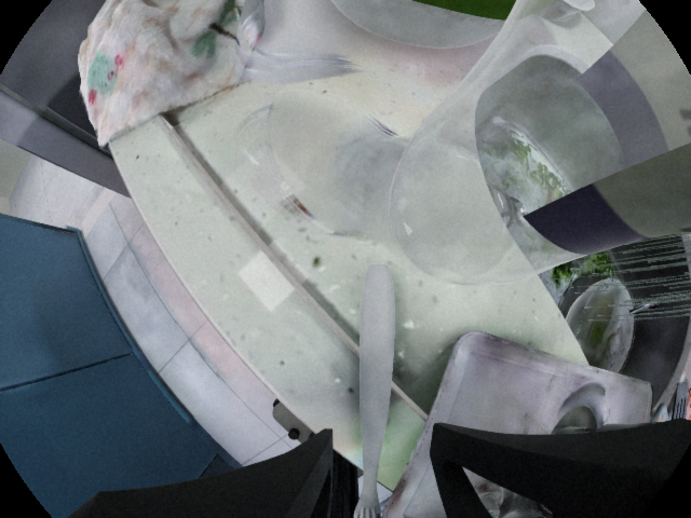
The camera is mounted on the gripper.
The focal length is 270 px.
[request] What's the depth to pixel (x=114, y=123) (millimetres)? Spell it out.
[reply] One hundred twenty millimetres
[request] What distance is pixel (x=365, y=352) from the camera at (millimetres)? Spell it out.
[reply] One hundred two millimetres
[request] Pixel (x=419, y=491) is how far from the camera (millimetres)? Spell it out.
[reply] Ninety-nine millimetres
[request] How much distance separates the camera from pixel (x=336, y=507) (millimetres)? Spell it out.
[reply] Four hundred twenty-five millimetres
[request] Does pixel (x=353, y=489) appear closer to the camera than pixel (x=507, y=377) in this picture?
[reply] No
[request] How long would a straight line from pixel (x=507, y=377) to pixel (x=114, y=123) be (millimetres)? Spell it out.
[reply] Three hundred millimetres
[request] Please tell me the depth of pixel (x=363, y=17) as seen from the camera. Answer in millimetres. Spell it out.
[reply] One hundred twenty-seven millimetres
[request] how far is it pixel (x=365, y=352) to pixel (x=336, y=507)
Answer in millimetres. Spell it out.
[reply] Six hundred seventeen millimetres
